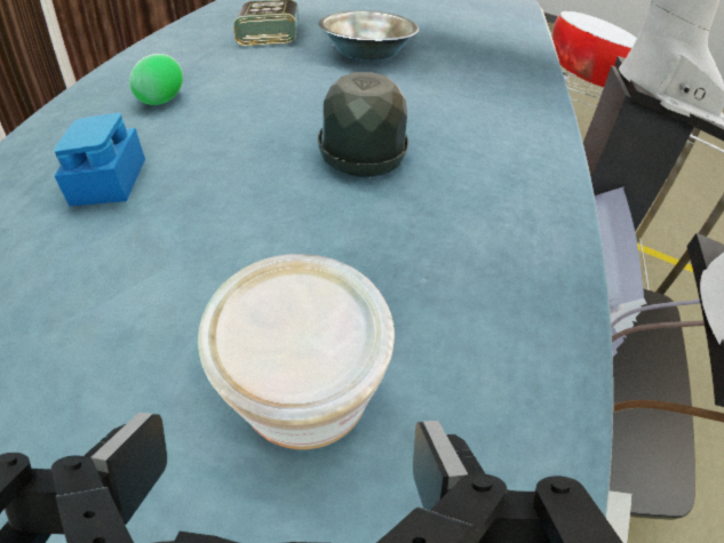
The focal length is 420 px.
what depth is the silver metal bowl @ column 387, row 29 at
about 55.3 cm
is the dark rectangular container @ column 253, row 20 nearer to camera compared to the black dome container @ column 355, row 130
no
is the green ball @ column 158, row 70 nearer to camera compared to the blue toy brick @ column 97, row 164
no
